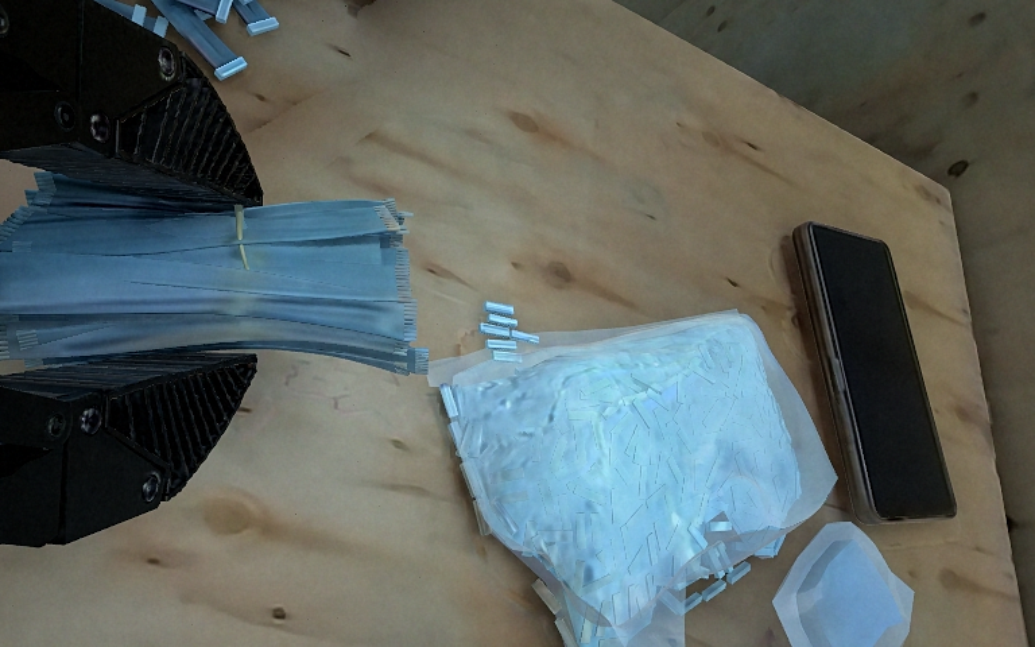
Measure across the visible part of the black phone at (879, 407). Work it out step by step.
True span: about 16.7 cm
Opposite edges: (834, 226), (908, 522)
Span in pixels = sqrt((908 - 834)^2 + (522 - 226)^2) = 305 px
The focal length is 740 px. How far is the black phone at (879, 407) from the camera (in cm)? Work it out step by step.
Depth = focal length * true span / span in pixels = 740 * 16.7 / 305 = 40.5 cm
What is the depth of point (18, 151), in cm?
12.7
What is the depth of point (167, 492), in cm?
15.1
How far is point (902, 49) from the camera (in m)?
0.629
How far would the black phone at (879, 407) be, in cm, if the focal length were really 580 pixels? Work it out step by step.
Depth = focal length * true span / span in pixels = 580 * 16.7 / 305 = 31.8 cm
